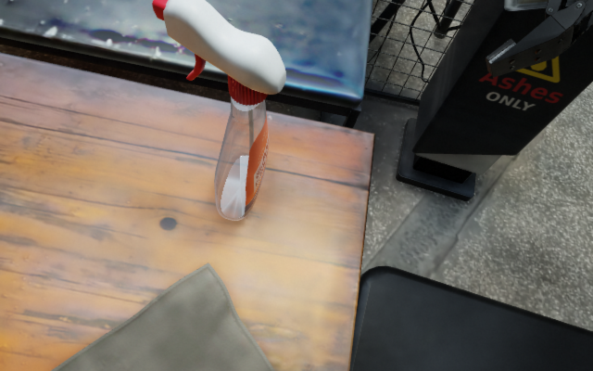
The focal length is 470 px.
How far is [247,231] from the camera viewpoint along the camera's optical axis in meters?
0.496

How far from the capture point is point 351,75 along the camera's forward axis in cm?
92.2

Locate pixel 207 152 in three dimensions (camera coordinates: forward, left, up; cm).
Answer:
(53.2, 10.1, 3.7)

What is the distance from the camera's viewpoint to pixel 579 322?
50.75 inches

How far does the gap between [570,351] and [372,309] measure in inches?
16.37

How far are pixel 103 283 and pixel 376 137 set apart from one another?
112.7cm

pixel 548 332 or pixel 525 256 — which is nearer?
pixel 548 332

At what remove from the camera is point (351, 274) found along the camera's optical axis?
49.2 centimetres

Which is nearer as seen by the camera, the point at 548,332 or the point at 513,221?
the point at 548,332

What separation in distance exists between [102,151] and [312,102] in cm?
50.1

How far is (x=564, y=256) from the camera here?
1376mm

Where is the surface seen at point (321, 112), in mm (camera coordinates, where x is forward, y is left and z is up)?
(1456, -79, 225)

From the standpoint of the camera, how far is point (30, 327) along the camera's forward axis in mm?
424

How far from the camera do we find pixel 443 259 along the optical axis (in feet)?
4.282

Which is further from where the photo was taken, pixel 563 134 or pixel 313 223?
pixel 563 134

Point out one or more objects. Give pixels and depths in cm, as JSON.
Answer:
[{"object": "black wire mesh fence", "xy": [369, 93], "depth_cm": 150.9}, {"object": "clear spray bottle", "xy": [230, 181], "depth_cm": 42.0}]

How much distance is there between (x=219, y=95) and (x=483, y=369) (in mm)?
1023

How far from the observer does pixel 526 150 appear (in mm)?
1535
